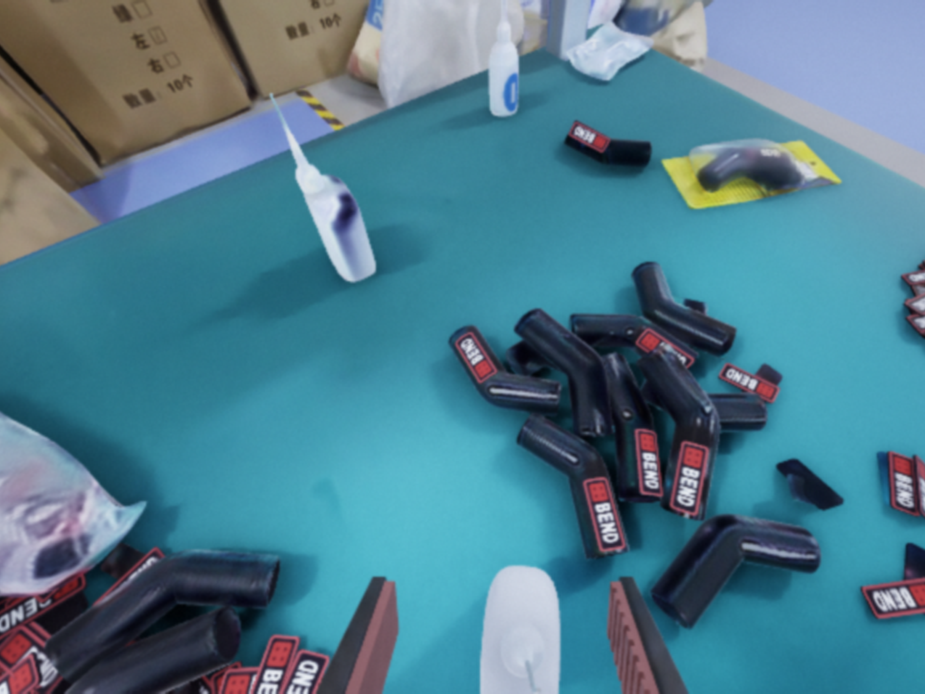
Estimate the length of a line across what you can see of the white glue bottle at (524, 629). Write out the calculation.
Real span ≈ 2.8 cm
Edges: (483, 629), (560, 629)
Apparent span = 560 - 483 = 77 px
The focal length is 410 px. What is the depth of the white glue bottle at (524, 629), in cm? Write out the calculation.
Depth = focal length · real span / apparent span = 410 · 2.8 / 77 = 14.9 cm
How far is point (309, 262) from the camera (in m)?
0.327
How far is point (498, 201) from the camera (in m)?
0.364
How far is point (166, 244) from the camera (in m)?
0.337
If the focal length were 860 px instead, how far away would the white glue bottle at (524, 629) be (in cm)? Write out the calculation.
Depth = focal length · real span / apparent span = 860 · 2.8 / 77 = 31.3 cm
